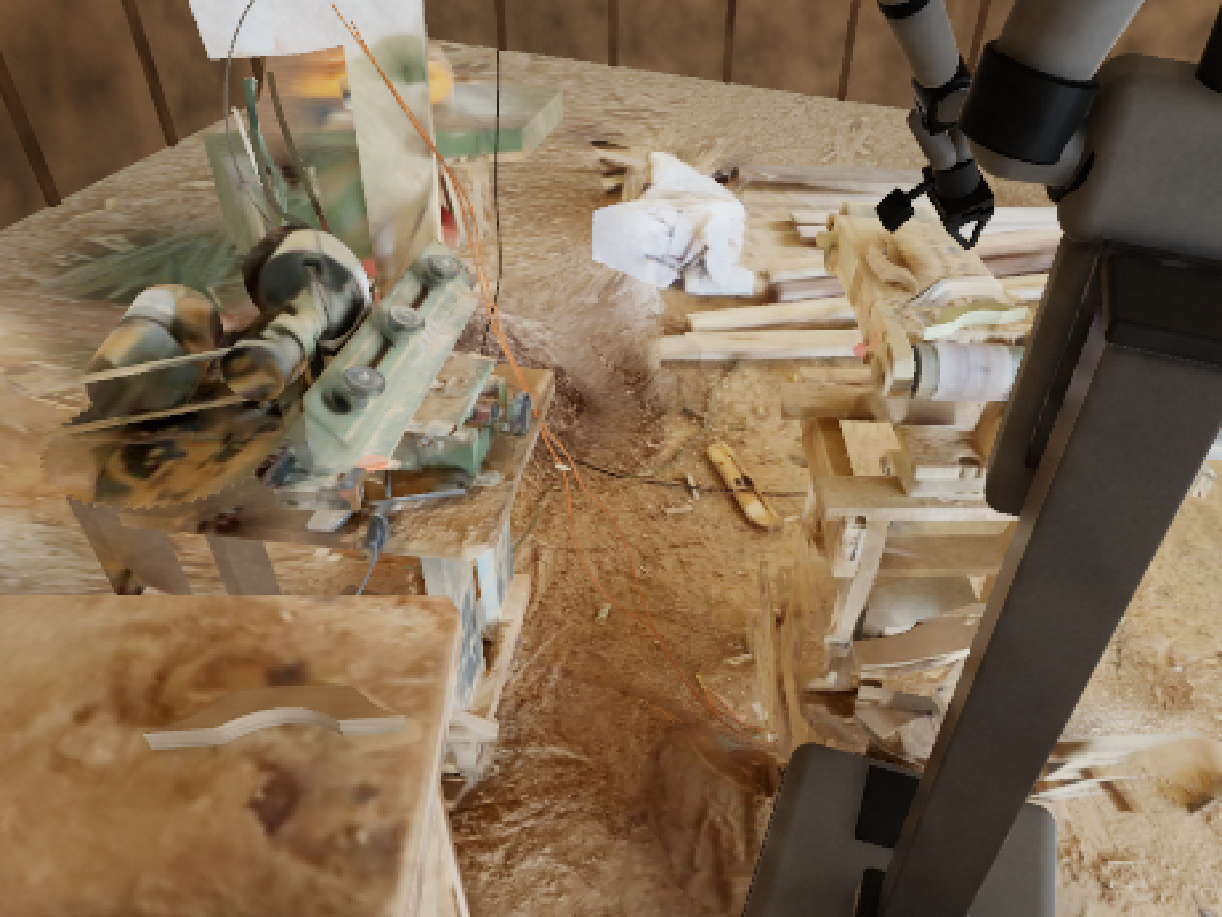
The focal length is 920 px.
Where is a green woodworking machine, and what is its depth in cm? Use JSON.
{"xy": [322, 463], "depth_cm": 112.8}
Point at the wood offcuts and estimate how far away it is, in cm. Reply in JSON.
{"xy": [816, 703], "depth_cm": 154.9}
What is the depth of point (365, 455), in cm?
117.3
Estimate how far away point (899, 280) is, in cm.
138.1
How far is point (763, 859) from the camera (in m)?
1.481
